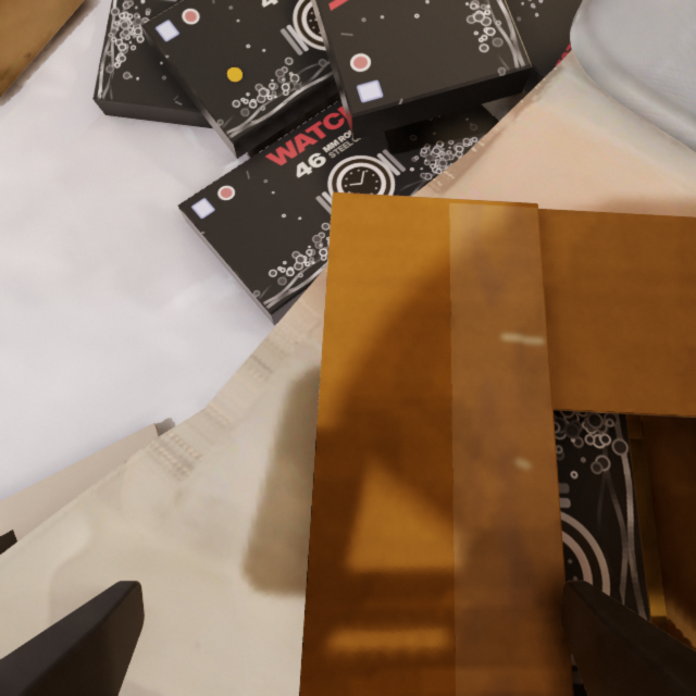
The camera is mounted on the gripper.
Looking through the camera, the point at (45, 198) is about 0.273 m away.
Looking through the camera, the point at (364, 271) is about 0.123 m away.
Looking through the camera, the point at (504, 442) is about 0.111 m away.
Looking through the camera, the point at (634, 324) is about 0.123 m away.
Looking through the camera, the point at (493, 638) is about 0.099 m away.
